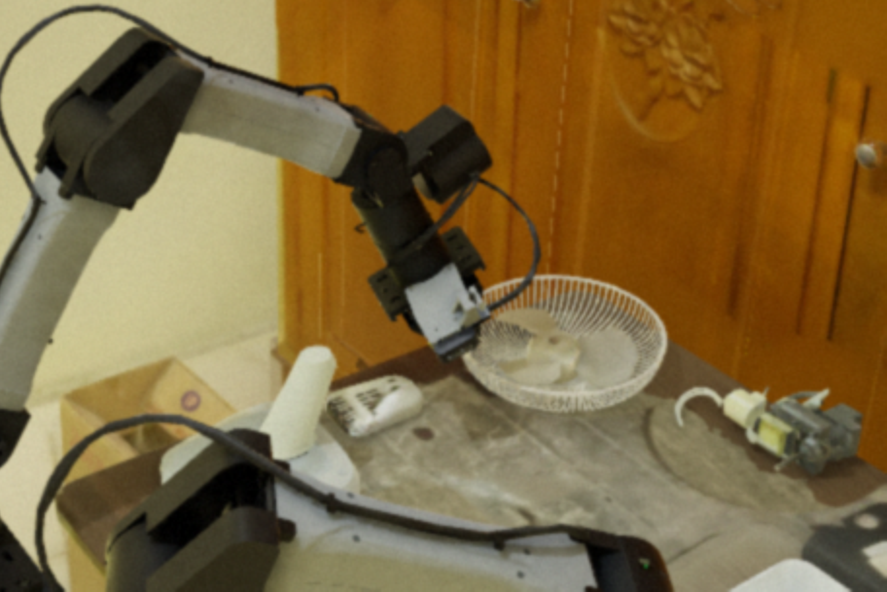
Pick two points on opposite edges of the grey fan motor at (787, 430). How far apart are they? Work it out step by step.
Actual size ≈ 10.3 cm
Edge pixels: (746, 429), (859, 433)
Size in the image = sqrt((859 - 746)^2 + (433 - 429)^2) = 113 px
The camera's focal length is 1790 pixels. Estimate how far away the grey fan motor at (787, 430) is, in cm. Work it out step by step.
Depth = focal length * actual size / size in the image = 1790 * 10.3 / 113 = 163.2 cm
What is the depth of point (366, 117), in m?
1.56
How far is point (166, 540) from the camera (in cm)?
93.7
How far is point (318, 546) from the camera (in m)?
0.89
